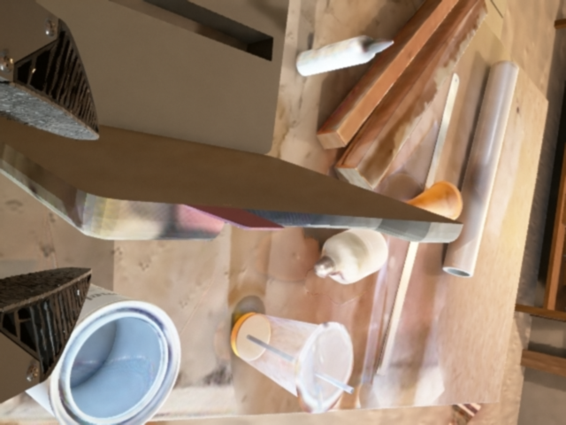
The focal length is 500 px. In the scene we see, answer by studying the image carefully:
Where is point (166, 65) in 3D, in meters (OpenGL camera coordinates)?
(-0.110, 0.138, -0.467)

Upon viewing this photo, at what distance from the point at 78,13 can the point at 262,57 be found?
0.223m

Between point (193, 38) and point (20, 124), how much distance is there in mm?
224

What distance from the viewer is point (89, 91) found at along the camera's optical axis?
17.6 centimetres

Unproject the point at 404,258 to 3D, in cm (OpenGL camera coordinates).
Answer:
(22.8, -8.7, -92.9)

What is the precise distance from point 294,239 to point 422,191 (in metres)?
0.367

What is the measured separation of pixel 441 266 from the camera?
1.039m

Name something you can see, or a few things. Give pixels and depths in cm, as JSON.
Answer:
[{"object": "glue bottle", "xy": [328, 58], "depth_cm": 64.1}, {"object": "reddish-brown wooden strip", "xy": [376, 74], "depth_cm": 77.3}, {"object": "metal ruler", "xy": [398, 304], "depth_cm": 91.7}, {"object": "white light bulb", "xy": [368, 248], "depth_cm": 71.5}, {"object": "long pale tube", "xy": [492, 101], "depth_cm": 109.5}, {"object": "clear plastic cup", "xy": [317, 372], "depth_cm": 53.1}]

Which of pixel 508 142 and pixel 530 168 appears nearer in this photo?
pixel 508 142

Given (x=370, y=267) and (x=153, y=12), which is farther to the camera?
(x=370, y=267)

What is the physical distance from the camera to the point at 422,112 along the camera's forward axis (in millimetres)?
838

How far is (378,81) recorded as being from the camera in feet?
2.487

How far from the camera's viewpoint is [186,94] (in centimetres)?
48.5

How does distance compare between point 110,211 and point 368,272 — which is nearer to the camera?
point 110,211

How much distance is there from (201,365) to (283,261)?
0.179 metres

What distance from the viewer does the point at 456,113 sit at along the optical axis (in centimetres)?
104.8

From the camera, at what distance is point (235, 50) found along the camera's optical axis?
1.725ft

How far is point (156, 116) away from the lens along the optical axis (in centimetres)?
46.2
